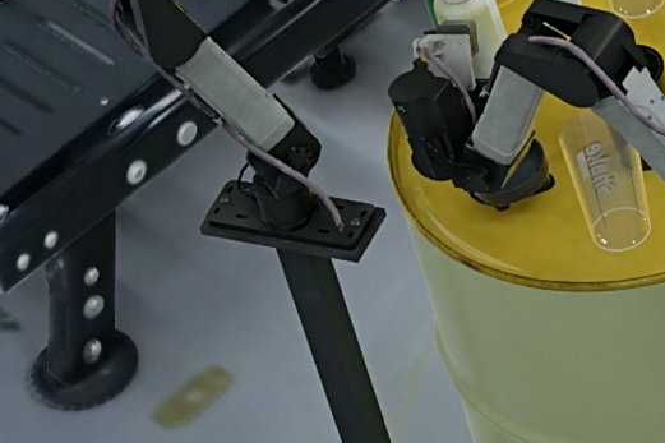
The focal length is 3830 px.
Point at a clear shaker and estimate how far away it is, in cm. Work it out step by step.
Position in the image: (605, 180)
Opposite edges: (575, 189), (641, 167)
Apparent size = sqrt((641 - 575)^2 + (189 - 167)^2) = 70 px
True size ≈ 7.9 cm
Depth = focal length * true size / apparent size = 3830 * 7.9 / 70 = 432.2 cm
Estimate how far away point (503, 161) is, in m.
4.276
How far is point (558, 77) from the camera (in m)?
4.102
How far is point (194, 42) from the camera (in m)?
4.236
